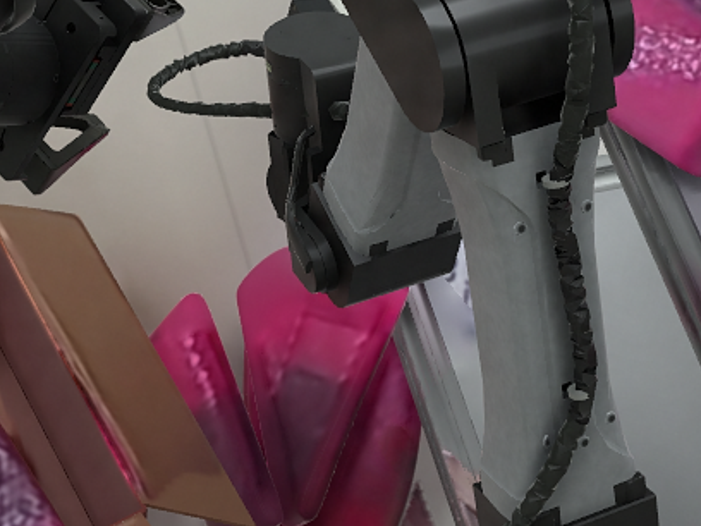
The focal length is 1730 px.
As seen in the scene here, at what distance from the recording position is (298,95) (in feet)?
3.156

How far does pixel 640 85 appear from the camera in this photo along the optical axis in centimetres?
113.2

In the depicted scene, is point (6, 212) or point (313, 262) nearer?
point (313, 262)

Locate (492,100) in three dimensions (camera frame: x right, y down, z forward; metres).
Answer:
(0.058, -0.067, 0.709)

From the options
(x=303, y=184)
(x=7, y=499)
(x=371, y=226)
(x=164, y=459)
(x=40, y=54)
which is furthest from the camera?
(x=7, y=499)

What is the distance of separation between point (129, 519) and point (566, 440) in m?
0.807

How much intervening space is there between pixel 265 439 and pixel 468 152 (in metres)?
1.069

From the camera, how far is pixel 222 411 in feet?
5.735

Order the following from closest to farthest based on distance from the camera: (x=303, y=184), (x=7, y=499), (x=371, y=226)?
(x=371, y=226) < (x=303, y=184) < (x=7, y=499)

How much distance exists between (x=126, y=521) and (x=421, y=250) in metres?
0.664

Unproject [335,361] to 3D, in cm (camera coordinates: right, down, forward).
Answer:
(-1.5, 10.0, 173.9)

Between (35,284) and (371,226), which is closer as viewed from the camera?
(371,226)

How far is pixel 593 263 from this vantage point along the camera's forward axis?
764 mm

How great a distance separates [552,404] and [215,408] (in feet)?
3.300

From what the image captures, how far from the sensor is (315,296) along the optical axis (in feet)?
5.922

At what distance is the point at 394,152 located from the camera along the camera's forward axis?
2.792 ft

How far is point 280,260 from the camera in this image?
185.6cm

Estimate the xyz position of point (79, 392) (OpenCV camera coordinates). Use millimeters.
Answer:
(-247, 118, 1571)

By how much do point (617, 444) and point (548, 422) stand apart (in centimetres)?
4.1

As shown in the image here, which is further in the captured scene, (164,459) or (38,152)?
(164,459)

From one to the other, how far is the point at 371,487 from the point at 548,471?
97.5 cm

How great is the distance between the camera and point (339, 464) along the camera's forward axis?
1748 millimetres

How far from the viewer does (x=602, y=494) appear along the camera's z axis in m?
0.804
